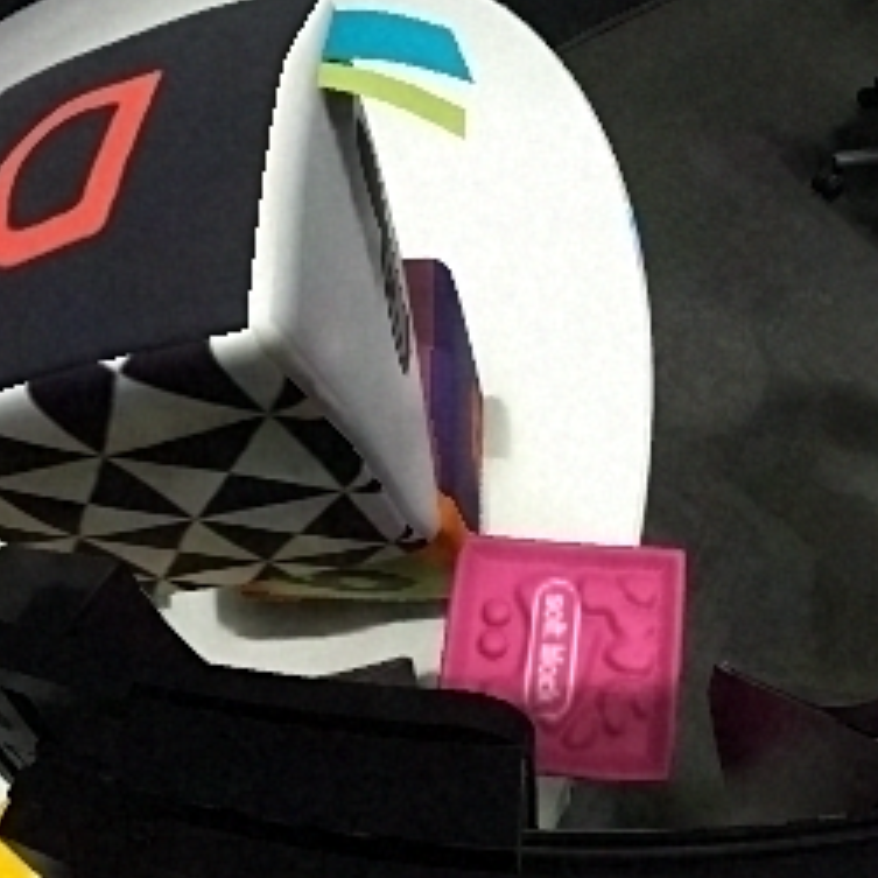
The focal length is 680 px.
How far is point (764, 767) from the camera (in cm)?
10.9
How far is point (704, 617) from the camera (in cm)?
90.2
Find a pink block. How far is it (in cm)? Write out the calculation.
Position in the image: (620, 603)
Opposite edges: (444, 649), (679, 668)
Span in pixels = √((679 - 444)² + (668 - 649)²) = 236 px
Physical span ≈ 5.3 cm
Distance from the camera = focal length · physical span / span in pixels = 680 · 5.3 / 236 = 15.3 cm
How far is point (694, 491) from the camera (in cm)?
99.3
